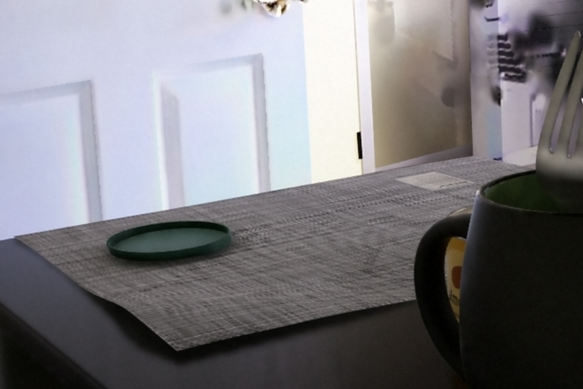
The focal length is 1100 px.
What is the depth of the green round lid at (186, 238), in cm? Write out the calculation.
Physical size ≈ 8.6 cm
Edges: (107, 247), (231, 234)
Size in the image = √((231 − 107)² + (247 − 234)²) = 125 px
Depth = focal length × physical size / size in the image = 1100 × 8.6 / 125 = 75.7 cm
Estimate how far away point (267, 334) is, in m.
0.603
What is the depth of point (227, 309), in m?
0.631
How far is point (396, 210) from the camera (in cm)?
87.2
